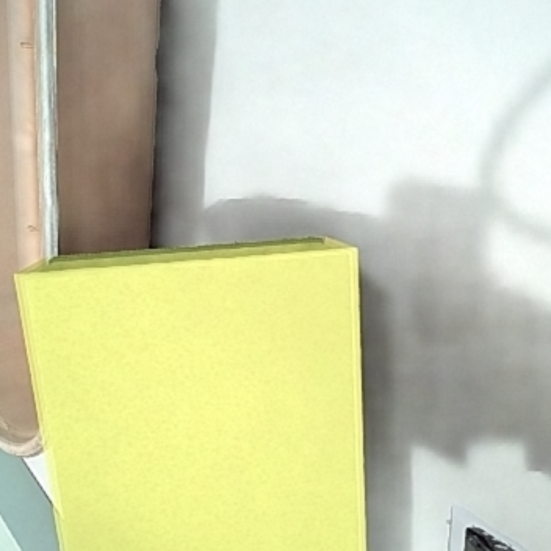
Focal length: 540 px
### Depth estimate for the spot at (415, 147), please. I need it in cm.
about 12.7 centimetres

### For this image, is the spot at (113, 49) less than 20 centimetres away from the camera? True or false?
true

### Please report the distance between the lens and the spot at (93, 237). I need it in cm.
about 15.4 centimetres

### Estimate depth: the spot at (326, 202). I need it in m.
about 0.143 metres

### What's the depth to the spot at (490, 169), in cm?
about 11.8 centimetres

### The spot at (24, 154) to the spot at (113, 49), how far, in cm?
about 9.4 centimetres

